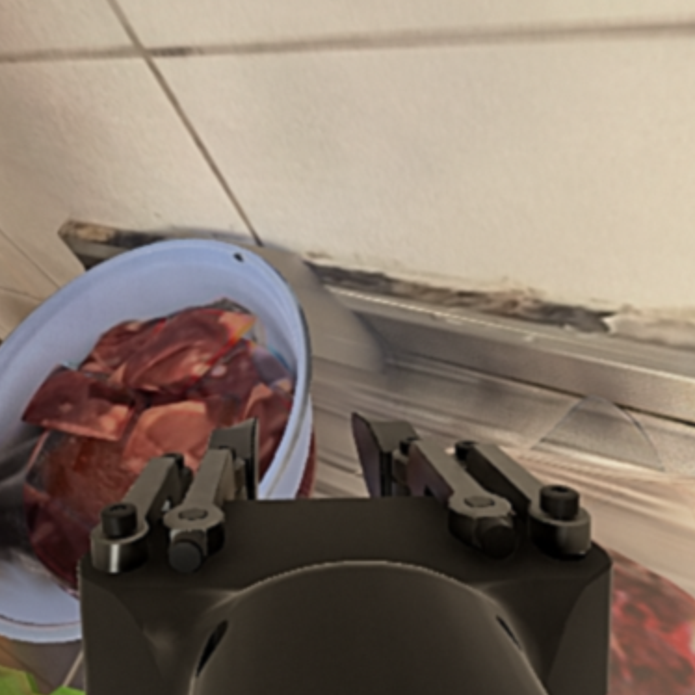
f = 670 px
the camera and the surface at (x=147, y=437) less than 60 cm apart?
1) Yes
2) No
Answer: 1
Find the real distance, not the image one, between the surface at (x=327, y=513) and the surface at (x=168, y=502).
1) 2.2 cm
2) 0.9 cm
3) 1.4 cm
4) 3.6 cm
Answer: 4
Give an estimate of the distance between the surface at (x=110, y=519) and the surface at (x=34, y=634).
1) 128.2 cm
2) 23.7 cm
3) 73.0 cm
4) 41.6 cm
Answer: 2
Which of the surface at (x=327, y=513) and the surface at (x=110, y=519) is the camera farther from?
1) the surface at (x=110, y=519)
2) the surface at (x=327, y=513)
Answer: 2
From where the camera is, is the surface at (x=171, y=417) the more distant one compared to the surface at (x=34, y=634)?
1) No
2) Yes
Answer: 2
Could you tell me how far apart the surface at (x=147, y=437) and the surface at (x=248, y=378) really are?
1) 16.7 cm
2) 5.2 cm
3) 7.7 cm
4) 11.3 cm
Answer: 3
